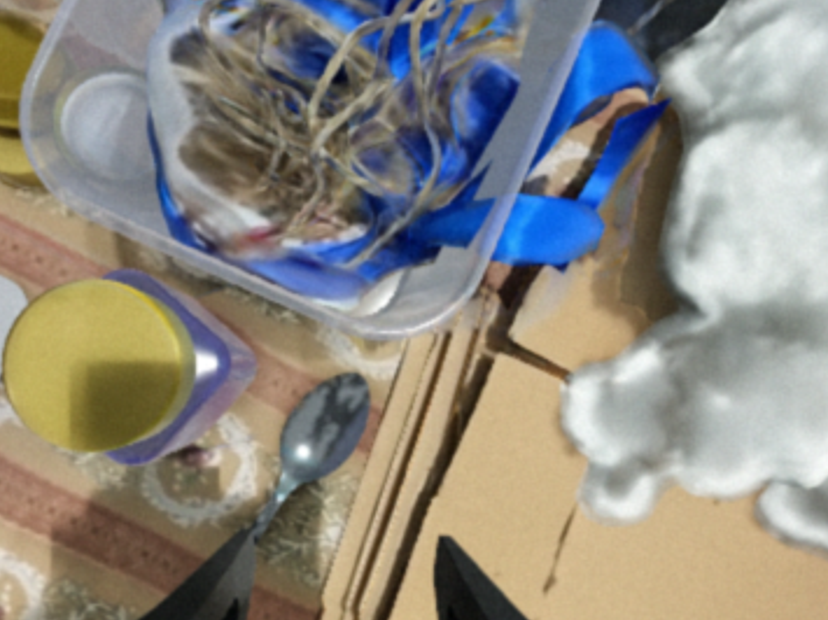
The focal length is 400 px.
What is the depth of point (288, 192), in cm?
19.2
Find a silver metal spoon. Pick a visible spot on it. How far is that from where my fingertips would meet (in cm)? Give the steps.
Where the fingertips would meet: pixel (345, 551), depth ~ 10.3 cm
Silver metal spoon: pixel (341, 418), depth ~ 21.8 cm
Ahead = object depth - fingertip depth = 21.8 - 10.3 = 11.5 cm
Right of the fingertips ~ -0.5 cm
Down from the fingertips ~ -1.9 cm
Straight-line distance = sqrt(ahead**2 + right**2 + down**2) = sqrt(11.5**2 + (-0.5)**2 + (-1.9)**2) = 11.7 cm
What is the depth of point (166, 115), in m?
0.158
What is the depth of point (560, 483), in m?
0.210
